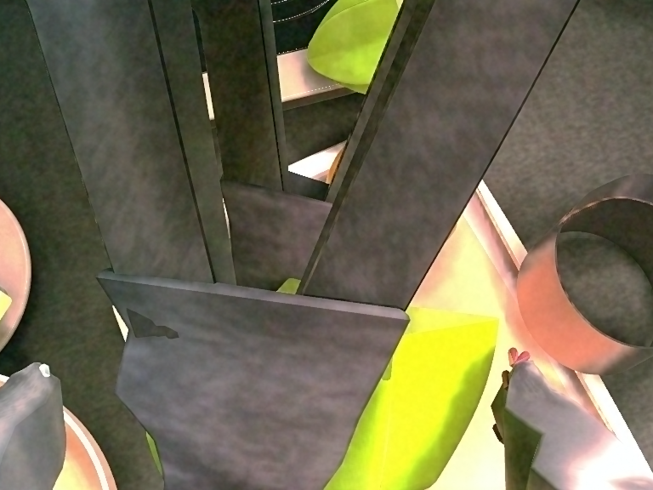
- Is distance camera to the spot at (439, 222) smaller than 15 centimeters? (yes/no)
- Yes.
- Estimate how far from the lens the spot at (249, 414) is. (in centimeters)
- 8.9 centimeters.
- what is distance of the spot at (194, 389) to the camera
(in centimeters)
- 8.8 centimeters.
- Which is the more faraway one, the spot at (311, 349) or the spot at (617, 76)?
- The spot at (617, 76).
- Tell me which of the spot at (121, 433) and the spot at (286, 475) sits nearer to the lens.
- The spot at (286, 475).
- What's the as-the-crow-flies distance from the spot at (286, 475) to the spot at (121, 433) (centimeters)?
- 26.6 centimeters.
- What's the distance between the spot at (249, 414) and the spot at (617, 76) (centimeters)?
- 32.9 centimeters.
